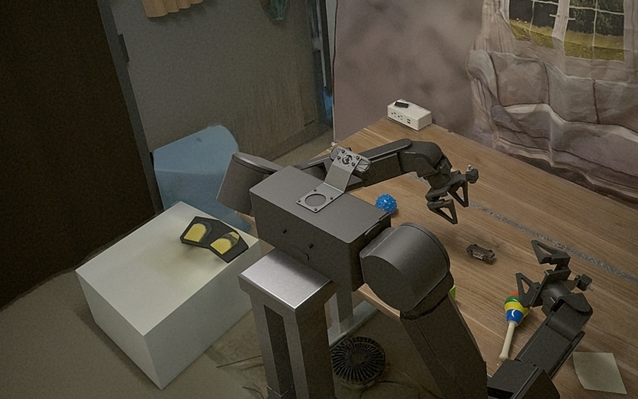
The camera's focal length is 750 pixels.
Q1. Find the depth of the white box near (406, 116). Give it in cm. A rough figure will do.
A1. ~249 cm

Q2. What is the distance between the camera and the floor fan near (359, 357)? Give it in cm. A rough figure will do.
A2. ~274 cm

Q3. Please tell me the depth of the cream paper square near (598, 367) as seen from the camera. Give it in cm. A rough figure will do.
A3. ~164 cm

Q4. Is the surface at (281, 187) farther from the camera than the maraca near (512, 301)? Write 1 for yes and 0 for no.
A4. 0

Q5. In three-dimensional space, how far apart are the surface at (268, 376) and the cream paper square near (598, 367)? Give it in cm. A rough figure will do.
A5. ~72 cm

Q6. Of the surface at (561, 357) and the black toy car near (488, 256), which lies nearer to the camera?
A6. The surface at (561, 357)

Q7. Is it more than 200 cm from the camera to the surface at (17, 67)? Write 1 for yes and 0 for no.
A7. 1

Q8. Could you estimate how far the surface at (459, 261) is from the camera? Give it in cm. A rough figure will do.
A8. ~196 cm

